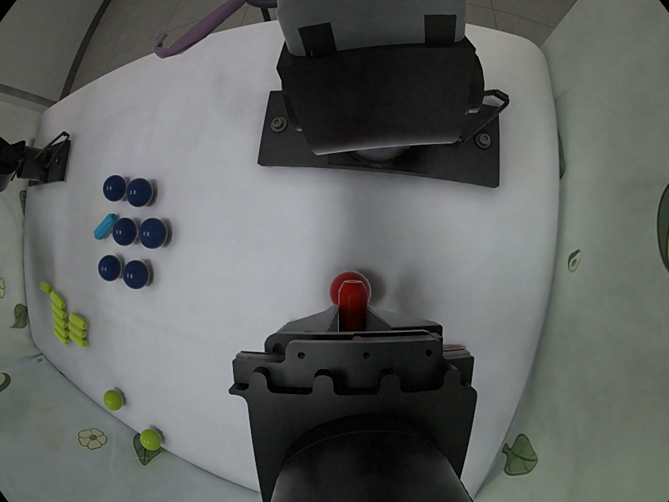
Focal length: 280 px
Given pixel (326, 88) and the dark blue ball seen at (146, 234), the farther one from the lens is the dark blue ball seen at (146, 234).
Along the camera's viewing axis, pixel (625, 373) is 90 mm out.
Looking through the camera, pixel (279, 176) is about 252 mm away.
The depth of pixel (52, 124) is 346 mm.
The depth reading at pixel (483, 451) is 223 mm.
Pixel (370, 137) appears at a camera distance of 112 mm.
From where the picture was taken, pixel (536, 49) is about 196 mm away.
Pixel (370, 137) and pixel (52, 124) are 701 mm apart.
